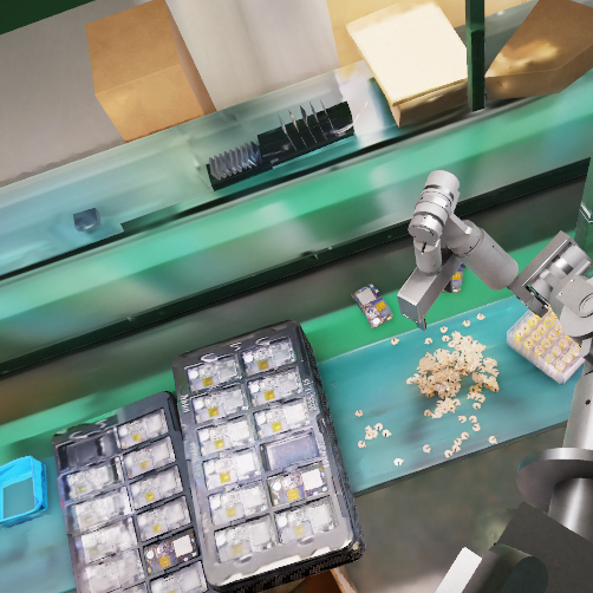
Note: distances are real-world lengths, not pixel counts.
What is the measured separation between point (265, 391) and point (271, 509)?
0.287 metres

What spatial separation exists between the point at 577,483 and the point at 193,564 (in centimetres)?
109.6

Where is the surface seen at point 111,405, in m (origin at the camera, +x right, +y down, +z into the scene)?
(-0.504, 0.299, 2.032)

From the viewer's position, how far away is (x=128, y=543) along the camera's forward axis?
178.7 cm

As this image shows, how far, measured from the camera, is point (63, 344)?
2.161 meters

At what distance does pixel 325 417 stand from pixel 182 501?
418 millimetres

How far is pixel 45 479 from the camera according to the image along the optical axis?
194.6 centimetres

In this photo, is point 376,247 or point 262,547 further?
point 376,247

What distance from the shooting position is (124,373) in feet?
6.805

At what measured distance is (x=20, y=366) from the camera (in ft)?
7.073

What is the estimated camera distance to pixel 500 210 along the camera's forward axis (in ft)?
6.758

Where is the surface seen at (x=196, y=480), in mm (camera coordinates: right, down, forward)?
(-230, 425, 1702)

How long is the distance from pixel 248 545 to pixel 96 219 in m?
1.201

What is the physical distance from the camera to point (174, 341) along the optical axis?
2089 millimetres

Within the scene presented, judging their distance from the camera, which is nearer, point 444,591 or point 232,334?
point 444,591

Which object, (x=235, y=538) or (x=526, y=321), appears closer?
(x=235, y=538)

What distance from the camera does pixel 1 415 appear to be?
6.885ft

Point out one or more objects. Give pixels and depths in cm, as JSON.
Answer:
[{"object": "dark circuit board", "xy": [295, 486], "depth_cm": 165.0}]
